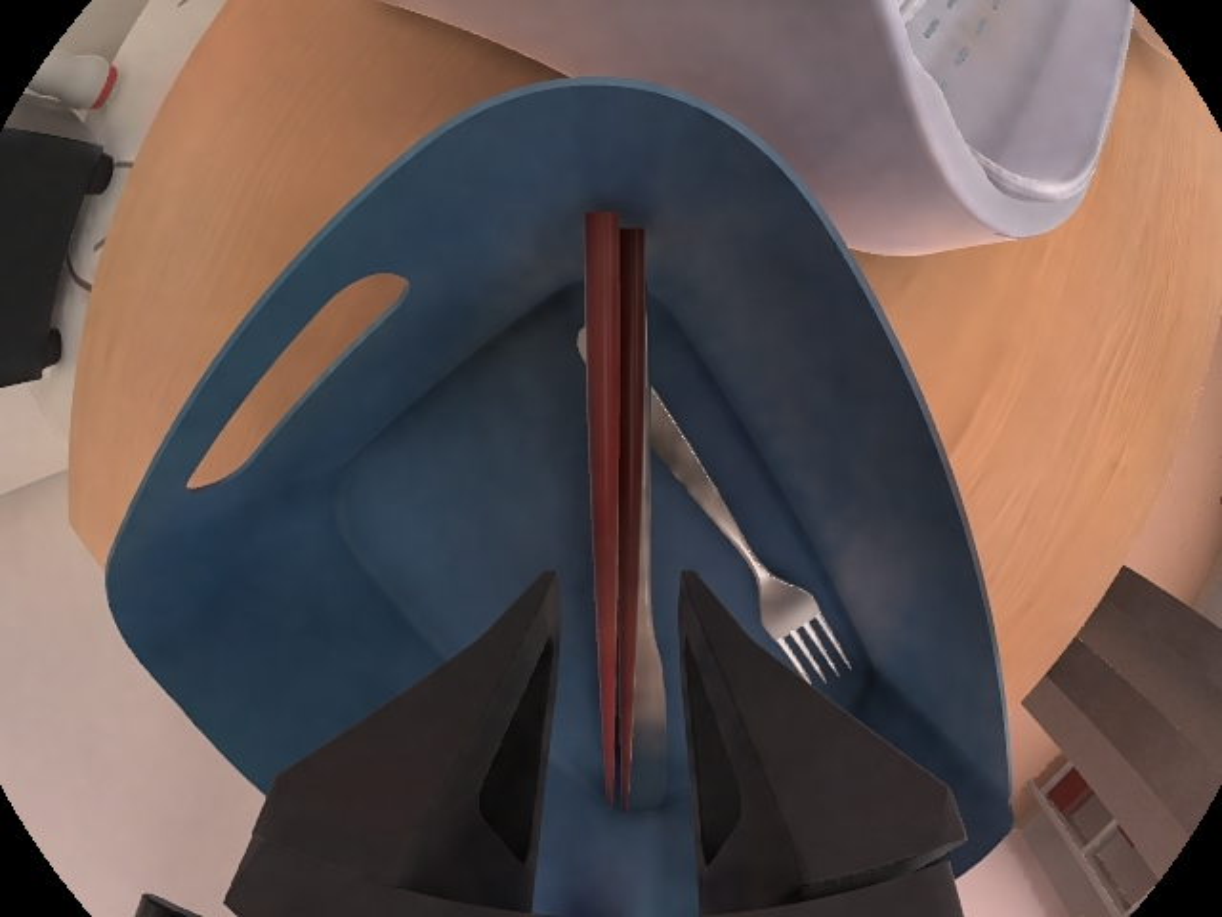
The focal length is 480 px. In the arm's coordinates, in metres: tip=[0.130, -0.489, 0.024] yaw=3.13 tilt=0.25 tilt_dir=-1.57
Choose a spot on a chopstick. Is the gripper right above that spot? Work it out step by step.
Chopstick: pixel (606, 589)
Spot straight below the gripper: (620, 562)
Offset right in the picture: about -0.003 m
Offset up in the picture: about -0.006 m
Picture right, in the arm's axes = (cos(yaw), sin(yaw)) = (cos(3.13), sin(3.13)) = (-1.000, 0.012)
Picture up, in the arm's axes = (-sin(yaw), cos(yaw)) = (-0.012, -1.000)
Move = offset right * picture right + offset up * picture up = -0.003 * (-1.000, 0.012) + (-0.006) * (-0.012, -1.000) = (0.003, 0.006) m
Target = tip + move = (0.130, -0.489) + (0.003, 0.006) = (0.133, -0.483) m
Length of the move = sqrt(0.003^2 + 0.006^2) = 0.007 m
Lined up (within 0.02 m)? 0.007 < 0.02, so yes
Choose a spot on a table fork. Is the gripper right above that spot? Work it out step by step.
Table fork: pixel (785, 598)
Spot straight below the gripper: (620, 562)
Offset right in the picture: about 0.060 m
Offset up in the picture: about -0.037 m
Picture right, in the arm's axes = (cos(yaw), sin(yaw)) = (cos(3.13), sin(3.13)) = (-1.000, 0.012)
Picture up, in the arm's axes = (-sin(yaw), cos(yaw)) = (-0.012, -1.000)
Move = offset right * picture right + offset up * picture up = 0.060 * (-1.000, 0.012) + (-0.037) * (-0.012, -1.000) = (-0.060, 0.038) m
Target = tip + move = (0.130, -0.489) + (-0.060, 0.038) = (0.070, -0.451) m
Length of the move = sqrt((-0.060)^2 + 0.038^2) = 0.071 m
Lined up (within 0.02 m)? 0.071 >= 0.02, so no
